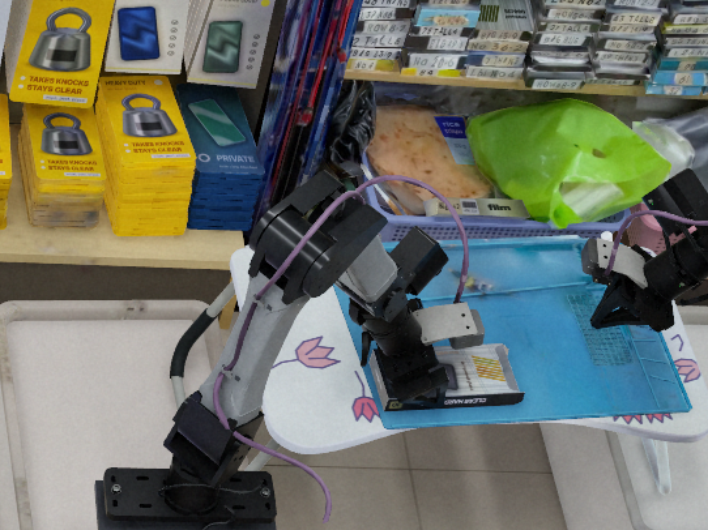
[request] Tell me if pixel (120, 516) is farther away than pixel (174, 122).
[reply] No.
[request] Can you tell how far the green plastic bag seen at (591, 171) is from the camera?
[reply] 3.66 metres.
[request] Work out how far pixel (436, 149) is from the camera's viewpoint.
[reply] 3.78 metres.
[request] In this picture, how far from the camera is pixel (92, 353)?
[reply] 3.44 metres.
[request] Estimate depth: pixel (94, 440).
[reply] 3.33 metres.
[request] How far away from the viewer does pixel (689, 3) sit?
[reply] 3.59 metres.
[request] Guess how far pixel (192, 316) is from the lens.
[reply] 3.51 metres.
